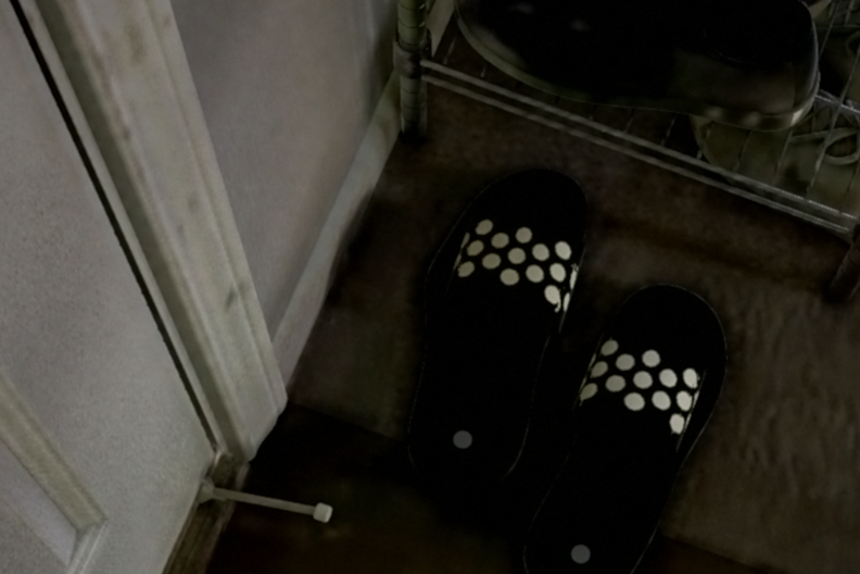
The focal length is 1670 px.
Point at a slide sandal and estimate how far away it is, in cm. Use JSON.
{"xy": [672, 387], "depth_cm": 134.6}
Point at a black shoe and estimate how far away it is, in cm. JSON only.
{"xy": [715, 59], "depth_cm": 125.8}
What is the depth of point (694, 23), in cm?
124.9
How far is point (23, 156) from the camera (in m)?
0.76
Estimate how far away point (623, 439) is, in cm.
135.9
